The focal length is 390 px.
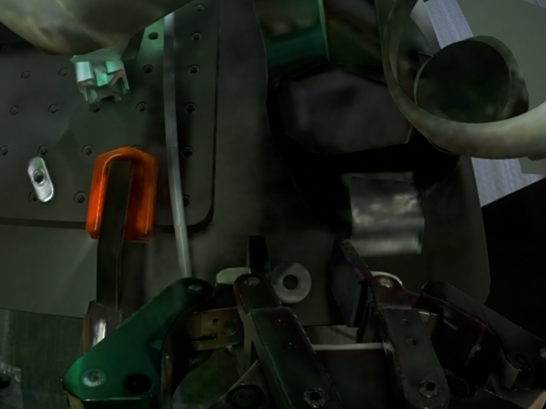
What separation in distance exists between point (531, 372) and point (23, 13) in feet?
0.46

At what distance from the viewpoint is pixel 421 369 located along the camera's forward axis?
81 millimetres

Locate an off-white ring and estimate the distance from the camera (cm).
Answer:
(484, 86), 13.4 cm

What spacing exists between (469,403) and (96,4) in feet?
0.38

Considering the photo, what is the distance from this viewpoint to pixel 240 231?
18.6 cm

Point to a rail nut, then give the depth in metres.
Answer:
(46, 187), 0.165 metres

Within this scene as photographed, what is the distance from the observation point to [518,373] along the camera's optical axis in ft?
0.27

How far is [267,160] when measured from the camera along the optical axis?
20.0 centimetres

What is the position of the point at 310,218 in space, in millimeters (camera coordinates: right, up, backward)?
(18, -7, -193)

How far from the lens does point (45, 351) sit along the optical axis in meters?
0.87

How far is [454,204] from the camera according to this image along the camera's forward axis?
20.7 cm

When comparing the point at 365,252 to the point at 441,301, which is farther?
the point at 365,252

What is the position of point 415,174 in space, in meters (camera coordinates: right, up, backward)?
(0.077, 0.016, -0.202)

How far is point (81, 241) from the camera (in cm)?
17.4

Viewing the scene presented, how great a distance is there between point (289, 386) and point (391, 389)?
0.085 ft

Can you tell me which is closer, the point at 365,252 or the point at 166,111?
the point at 166,111

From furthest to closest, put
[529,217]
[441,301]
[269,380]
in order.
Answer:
[529,217] > [441,301] > [269,380]

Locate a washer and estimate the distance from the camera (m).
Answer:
(304,291), 0.177 m

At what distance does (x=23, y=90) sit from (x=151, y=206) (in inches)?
4.45

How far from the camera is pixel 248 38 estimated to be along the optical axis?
22.7cm
